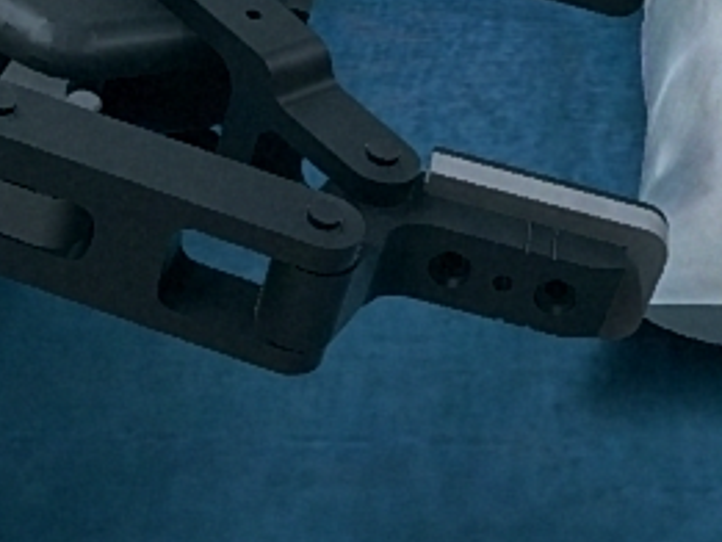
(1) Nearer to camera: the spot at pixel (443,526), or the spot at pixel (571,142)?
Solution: Between the spot at pixel (571,142) and the spot at pixel (443,526), the nearer to the camera turns out to be the spot at pixel (443,526).
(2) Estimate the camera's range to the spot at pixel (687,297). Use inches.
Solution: The camera sees the spot at pixel (687,297) at a depth of 21.6 in.
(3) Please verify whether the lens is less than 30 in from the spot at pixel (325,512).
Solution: yes
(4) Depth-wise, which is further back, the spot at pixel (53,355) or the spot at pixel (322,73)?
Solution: Of the pair the spot at pixel (53,355) and the spot at pixel (322,73), the one farther out is the spot at pixel (53,355).
